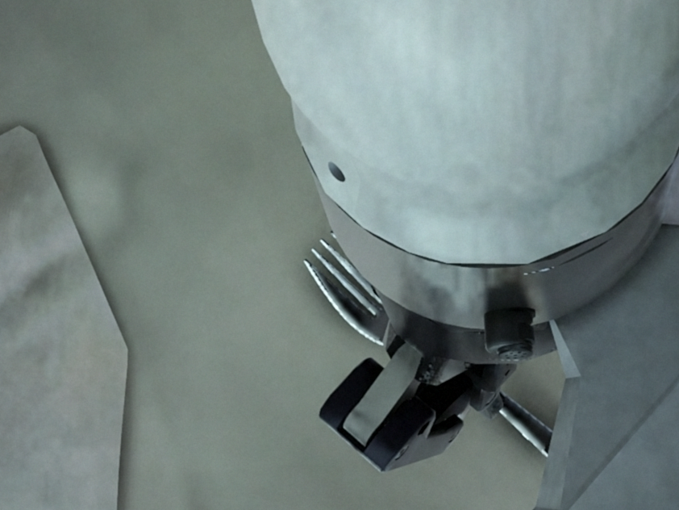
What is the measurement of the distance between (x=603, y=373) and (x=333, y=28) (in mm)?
144

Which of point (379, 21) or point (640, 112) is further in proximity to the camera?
point (640, 112)

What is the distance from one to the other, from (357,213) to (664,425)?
0.290 feet

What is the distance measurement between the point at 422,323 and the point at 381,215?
0.287 feet

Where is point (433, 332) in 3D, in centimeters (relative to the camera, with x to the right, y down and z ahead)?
(2.5, 2.1, 39.2)

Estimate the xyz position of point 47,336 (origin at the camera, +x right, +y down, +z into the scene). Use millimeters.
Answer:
(-121, 34, 614)

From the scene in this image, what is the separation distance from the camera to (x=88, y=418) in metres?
0.60

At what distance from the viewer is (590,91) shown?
0.801 feet

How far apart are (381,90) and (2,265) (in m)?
0.41

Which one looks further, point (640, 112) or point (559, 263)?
point (559, 263)

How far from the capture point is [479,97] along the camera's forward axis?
0.24 meters

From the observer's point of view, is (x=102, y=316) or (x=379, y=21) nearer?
(x=379, y=21)

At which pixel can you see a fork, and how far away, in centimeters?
(344, 304), 60.4 centimeters

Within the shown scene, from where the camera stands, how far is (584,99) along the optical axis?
24.6cm

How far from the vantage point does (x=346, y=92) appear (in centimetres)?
25.1

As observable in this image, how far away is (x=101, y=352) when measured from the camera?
613 mm

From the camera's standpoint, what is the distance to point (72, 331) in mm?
616

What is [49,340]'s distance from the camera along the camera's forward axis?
61.3cm
